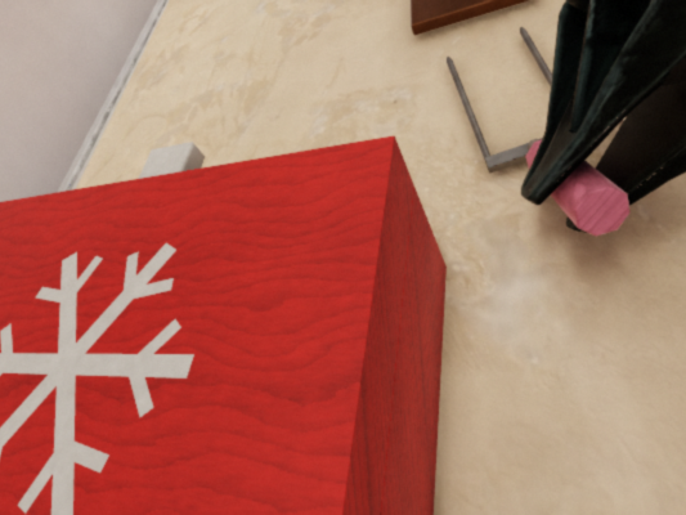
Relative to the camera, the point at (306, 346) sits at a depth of 5.6 in.
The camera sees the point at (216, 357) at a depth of 6.0 in.
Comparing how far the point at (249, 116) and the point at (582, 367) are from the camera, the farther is the point at (249, 116).
